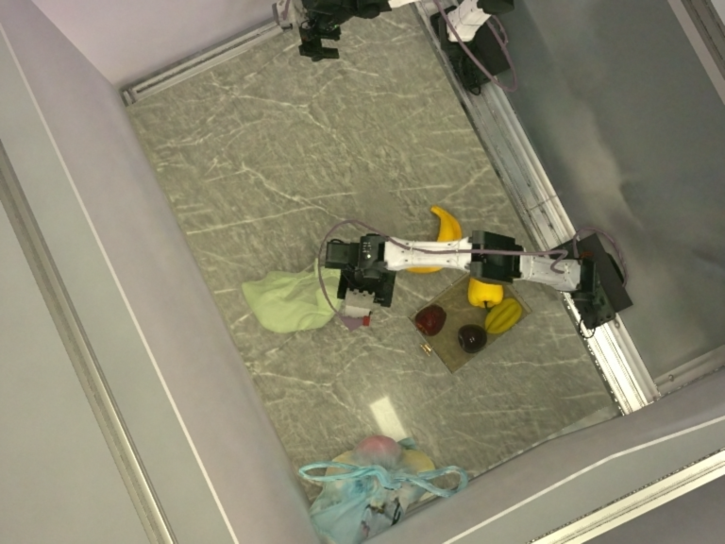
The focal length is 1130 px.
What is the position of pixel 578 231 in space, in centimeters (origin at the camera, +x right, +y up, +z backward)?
(48.2, 9.0, -251.9)

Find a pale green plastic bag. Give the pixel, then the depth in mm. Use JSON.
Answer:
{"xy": [273, 309], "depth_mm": 2432}

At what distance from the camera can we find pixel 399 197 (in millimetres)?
2589

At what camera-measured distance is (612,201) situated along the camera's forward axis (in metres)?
2.558

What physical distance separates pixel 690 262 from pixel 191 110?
1197 millimetres

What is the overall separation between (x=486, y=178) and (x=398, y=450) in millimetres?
650

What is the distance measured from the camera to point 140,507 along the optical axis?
159.9 centimetres

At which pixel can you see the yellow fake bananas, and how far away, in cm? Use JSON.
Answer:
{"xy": [453, 229], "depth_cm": 251.4}

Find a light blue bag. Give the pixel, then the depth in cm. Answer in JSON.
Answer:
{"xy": [384, 466], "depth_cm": 241.5}

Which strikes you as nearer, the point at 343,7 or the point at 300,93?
the point at 343,7

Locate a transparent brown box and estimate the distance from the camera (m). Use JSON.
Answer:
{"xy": [467, 311], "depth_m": 2.487}

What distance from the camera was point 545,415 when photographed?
8.232ft

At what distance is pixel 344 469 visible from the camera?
242.6 cm

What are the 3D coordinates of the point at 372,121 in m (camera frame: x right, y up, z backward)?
(0.023, 0.349, -2.616)

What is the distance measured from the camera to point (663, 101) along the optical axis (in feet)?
8.465

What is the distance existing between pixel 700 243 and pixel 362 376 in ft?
2.678

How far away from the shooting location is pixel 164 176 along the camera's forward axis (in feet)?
8.619

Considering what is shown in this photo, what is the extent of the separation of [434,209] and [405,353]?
1.090ft

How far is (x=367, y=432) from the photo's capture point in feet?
8.289

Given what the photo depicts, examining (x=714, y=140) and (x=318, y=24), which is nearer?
(x=318, y=24)
